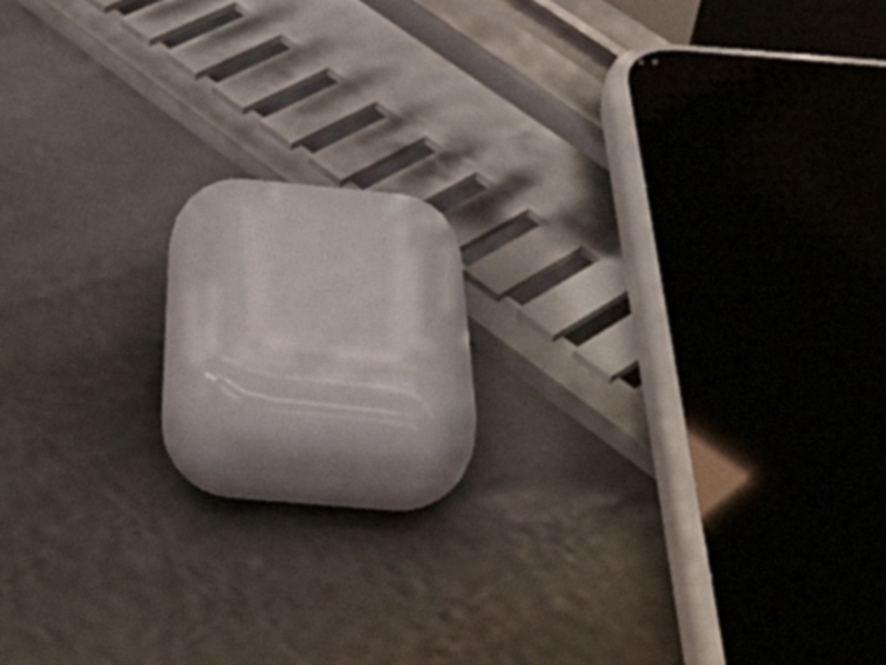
Would a ruler show the small white case at (347, 281) as wider than 2.2 centimetres? Answer in JSON.
Answer:
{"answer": true}
From this vantage point, how far off is the small white case at (347, 281)? Use cm. Answer in JSON.
Answer:
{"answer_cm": 33.8}
